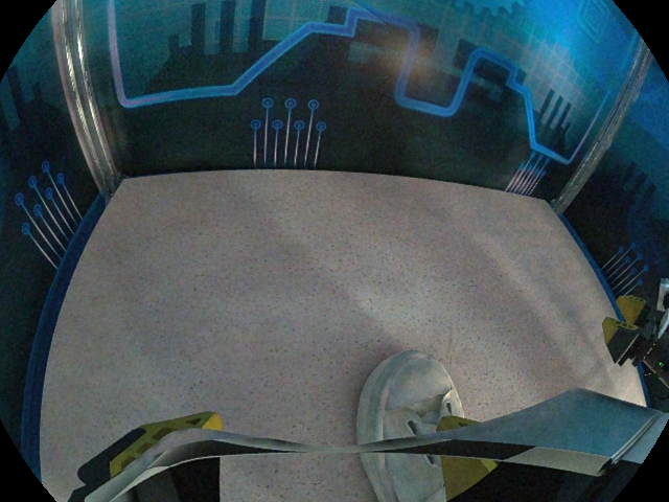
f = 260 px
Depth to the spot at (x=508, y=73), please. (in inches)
12.7 in
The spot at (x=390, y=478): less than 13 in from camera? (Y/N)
Y
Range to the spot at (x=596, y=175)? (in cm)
46.1 cm
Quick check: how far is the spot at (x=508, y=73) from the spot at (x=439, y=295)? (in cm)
43.1 cm
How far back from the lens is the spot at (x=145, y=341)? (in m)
0.219 m
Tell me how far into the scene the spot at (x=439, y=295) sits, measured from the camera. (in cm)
32.3 cm
